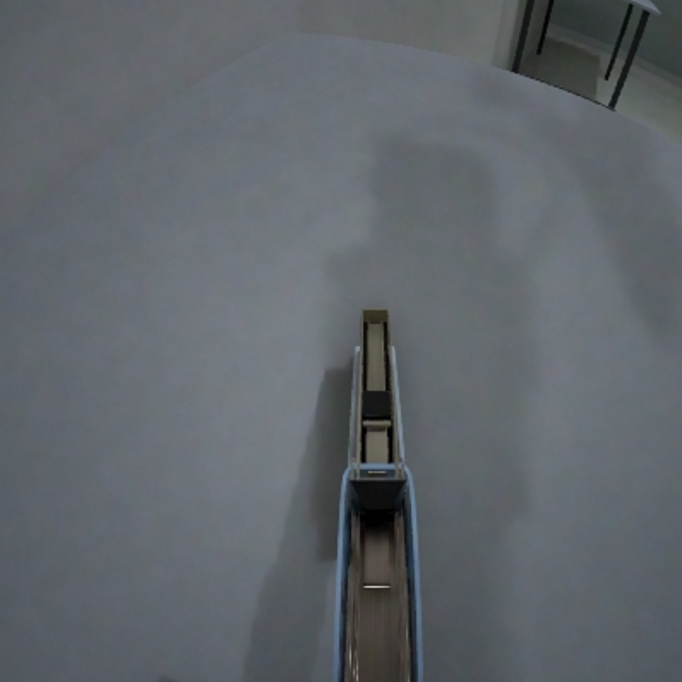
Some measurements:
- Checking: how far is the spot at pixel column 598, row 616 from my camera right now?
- 12.2cm
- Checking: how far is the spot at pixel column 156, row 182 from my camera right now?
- 27.6cm
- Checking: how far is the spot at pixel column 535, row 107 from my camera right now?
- 33.5cm
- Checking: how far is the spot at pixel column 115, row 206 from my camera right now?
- 26.5cm
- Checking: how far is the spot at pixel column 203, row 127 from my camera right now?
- 31.6cm
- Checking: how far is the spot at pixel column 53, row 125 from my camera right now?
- 26.5cm
